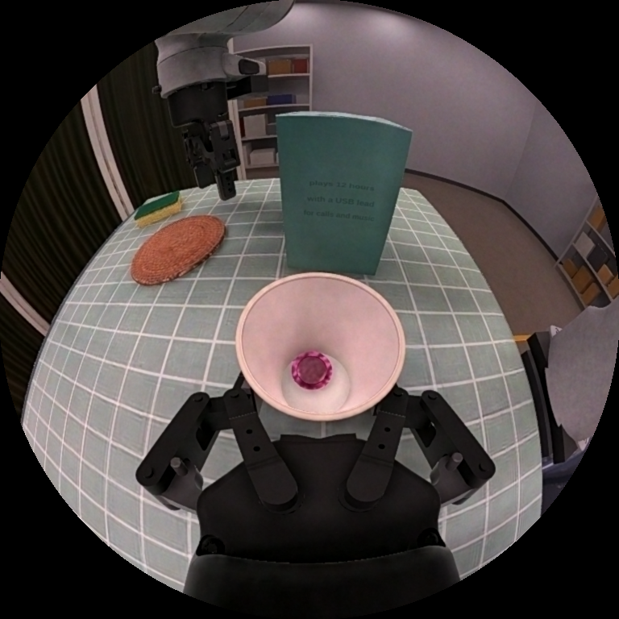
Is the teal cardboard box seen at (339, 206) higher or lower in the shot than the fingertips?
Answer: higher
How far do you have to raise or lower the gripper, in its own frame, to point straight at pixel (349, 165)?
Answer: 144 mm up
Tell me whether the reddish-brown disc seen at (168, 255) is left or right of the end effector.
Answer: left
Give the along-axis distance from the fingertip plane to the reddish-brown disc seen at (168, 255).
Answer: 130 mm
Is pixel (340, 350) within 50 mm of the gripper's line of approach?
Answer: yes
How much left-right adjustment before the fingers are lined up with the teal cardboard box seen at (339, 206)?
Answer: 22 mm to the right
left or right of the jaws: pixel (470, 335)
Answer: right
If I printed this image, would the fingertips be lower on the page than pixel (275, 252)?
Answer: yes
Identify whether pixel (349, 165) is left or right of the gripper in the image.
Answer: right
